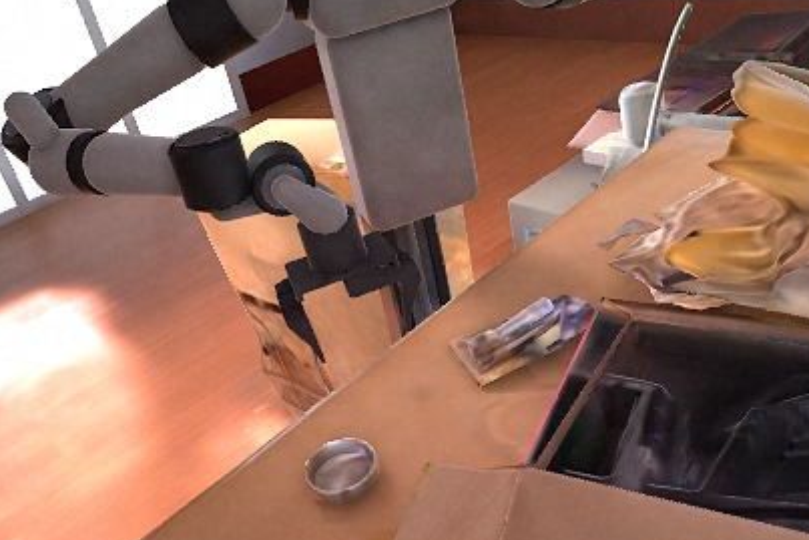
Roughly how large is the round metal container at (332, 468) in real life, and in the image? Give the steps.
Physical size ~ 8.0 cm
Opposite edges: (308, 487), (374, 454)
Size in pixels = sqrt((374 - 308)**2 + (487 - 454)**2) = 74 px
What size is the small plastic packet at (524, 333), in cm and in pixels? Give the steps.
Physical size ~ 18.0 cm
Opposite edges: (463, 365), (587, 302)
Size in pixels = sqrt((587 - 463)**2 + (365 - 302)**2) = 139 px
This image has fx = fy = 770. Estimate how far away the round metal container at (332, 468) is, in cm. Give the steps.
Depth = focal length * physical size / size in pixels = 770 * 8.0 / 74 = 83.2 cm
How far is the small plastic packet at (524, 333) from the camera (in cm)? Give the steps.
Depth = focal length * physical size / size in pixels = 770 * 18.0 / 139 = 99.7 cm
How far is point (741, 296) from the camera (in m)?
0.794
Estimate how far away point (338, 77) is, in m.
0.967
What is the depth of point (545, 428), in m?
0.713
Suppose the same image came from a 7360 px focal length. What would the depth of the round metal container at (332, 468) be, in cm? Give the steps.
Depth = focal length * physical size / size in pixels = 7360 * 8.0 / 74 = 795.7 cm
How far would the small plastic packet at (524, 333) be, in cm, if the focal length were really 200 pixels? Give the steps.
Depth = focal length * physical size / size in pixels = 200 * 18.0 / 139 = 25.9 cm
